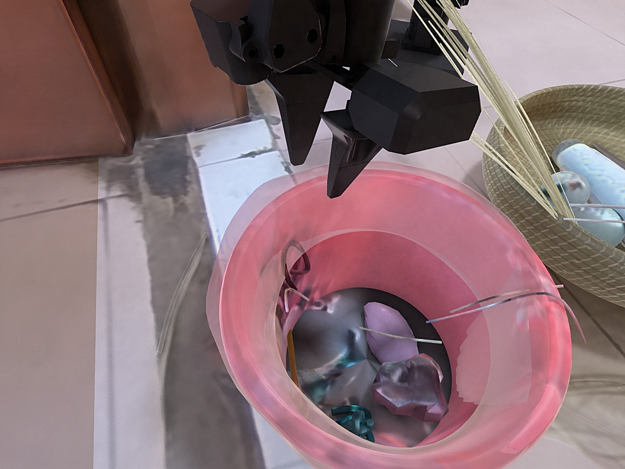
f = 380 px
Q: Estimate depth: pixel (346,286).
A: 41.3 cm from the camera.
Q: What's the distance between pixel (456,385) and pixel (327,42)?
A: roughly 30.5 cm
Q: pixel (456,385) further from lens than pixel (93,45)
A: no
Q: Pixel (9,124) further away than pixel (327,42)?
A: yes
